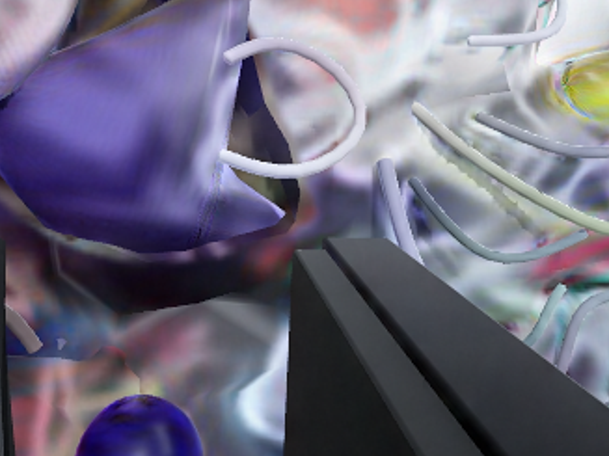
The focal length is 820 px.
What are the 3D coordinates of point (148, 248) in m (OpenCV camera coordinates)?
(-0.025, 0.003, 0.127)

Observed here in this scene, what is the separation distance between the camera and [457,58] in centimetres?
13.7

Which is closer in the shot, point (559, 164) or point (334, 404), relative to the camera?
point (334, 404)

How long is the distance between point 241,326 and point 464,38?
0.06 metres

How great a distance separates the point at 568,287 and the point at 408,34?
2.02 inches

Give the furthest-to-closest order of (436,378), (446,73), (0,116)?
(446,73), (0,116), (436,378)

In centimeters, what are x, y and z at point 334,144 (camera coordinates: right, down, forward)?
(0.5, -1.4, 13.6)

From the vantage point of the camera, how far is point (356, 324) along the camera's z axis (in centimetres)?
5.6

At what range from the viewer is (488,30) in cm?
13.5

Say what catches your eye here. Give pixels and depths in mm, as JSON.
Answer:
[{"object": "purple toy", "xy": [159, 179], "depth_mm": 122}]

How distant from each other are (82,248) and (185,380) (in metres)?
0.03

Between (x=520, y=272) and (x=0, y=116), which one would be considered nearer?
(x=0, y=116)

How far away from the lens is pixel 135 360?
129 mm

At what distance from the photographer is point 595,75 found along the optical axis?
0.516ft

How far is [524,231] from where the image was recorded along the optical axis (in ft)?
0.47

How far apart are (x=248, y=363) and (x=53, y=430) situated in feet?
0.11

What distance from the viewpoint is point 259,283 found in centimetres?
13.9

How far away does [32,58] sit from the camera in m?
0.12
